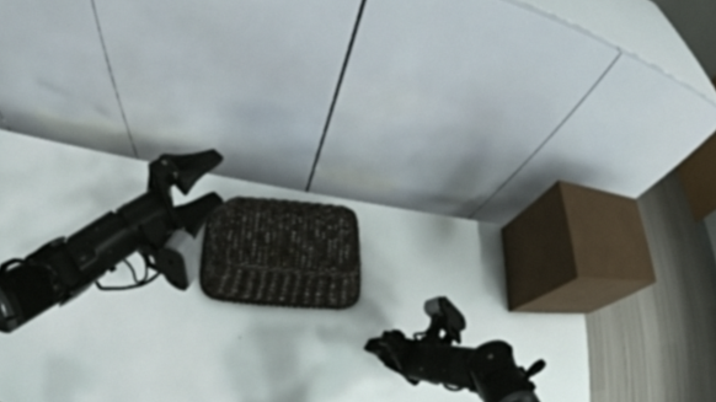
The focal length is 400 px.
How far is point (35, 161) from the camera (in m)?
0.749
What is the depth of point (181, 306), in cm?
64.3
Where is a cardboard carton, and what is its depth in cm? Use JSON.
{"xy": [572, 236], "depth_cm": 58.0}
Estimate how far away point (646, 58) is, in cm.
49.3
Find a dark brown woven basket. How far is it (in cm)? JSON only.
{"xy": [321, 294], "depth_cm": 65.1}
